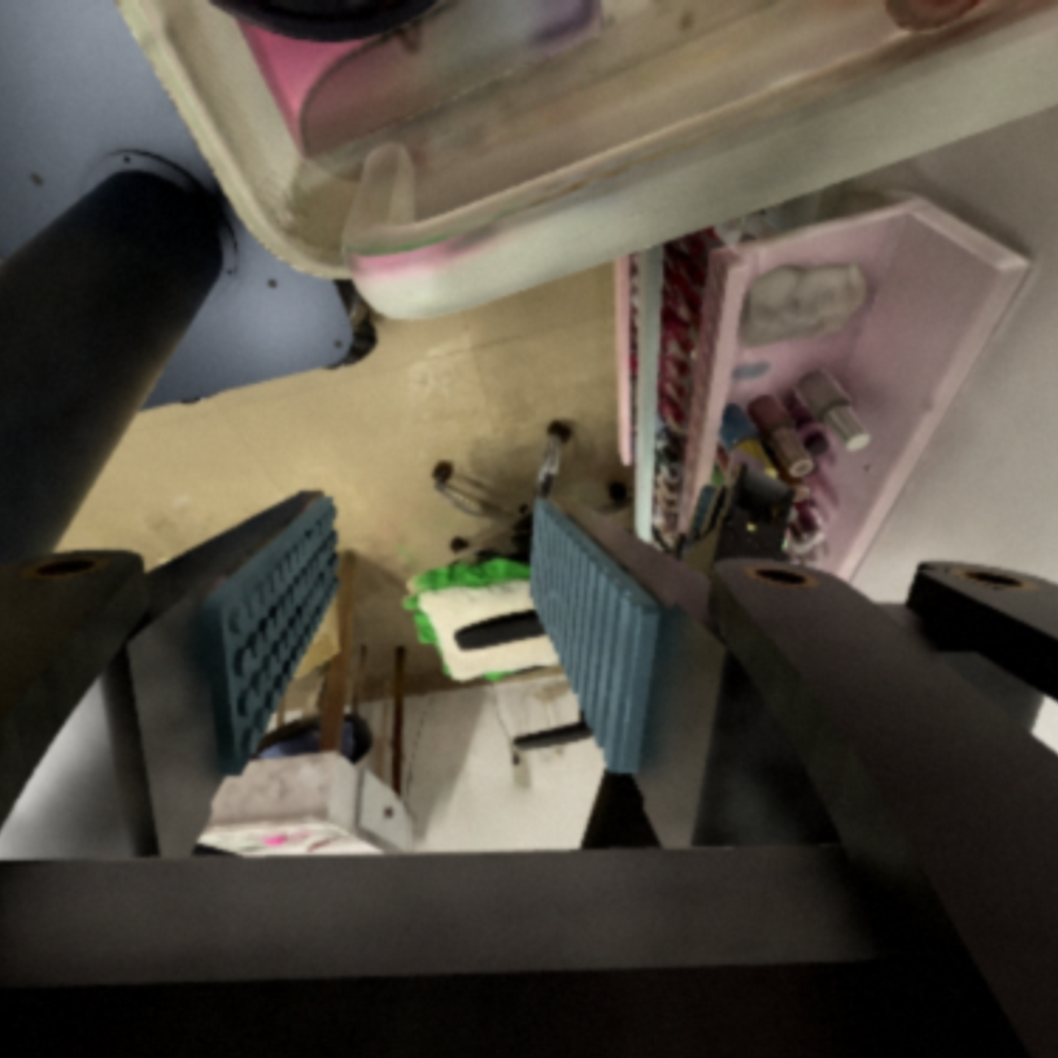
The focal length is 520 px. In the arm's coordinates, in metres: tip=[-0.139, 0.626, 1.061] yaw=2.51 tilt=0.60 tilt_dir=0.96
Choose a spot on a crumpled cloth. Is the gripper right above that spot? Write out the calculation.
Crumpled cloth: pixel (782, 311)
Spot straight below the gripper: (436, 12)
Offset right in the picture: about 0.255 m
Offset up in the picture: about -0.084 m
Picture right, in the arm's axes = (cos(yaw), sin(yaw)) = (cos(2.51), sin(2.51)) = (-0.807, 0.590)
Picture up, in the arm's axes = (-sin(yaw), cos(yaw)) = (-0.590, -0.807)
Move = offset right * picture right + offset up * picture up = 0.255 * (-0.807, 0.590) + (-0.084) * (-0.590, -0.807) = (-0.156, 0.218) m
Goal = tip + move = (-0.139, 0.626) + (-0.156, 0.218) = (-0.295, 0.844) m
Length of the move = sqrt((-0.156)^2 + 0.218^2) = 0.268 m
Lined up (within 0.02 m)? 0.268 >= 0.02, so no
